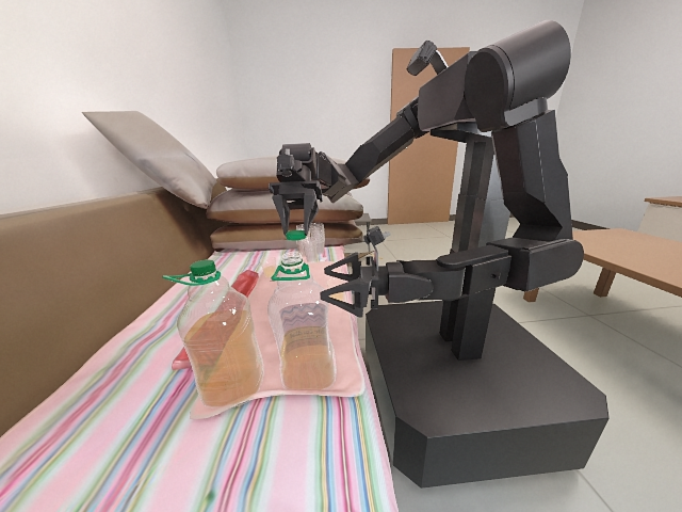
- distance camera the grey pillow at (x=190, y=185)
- 108.7 centimetres
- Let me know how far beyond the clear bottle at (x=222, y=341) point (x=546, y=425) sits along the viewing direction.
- 19.2 centimetres
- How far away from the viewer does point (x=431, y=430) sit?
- 63.3 centimetres
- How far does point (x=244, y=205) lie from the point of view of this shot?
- 124.6 centimetres
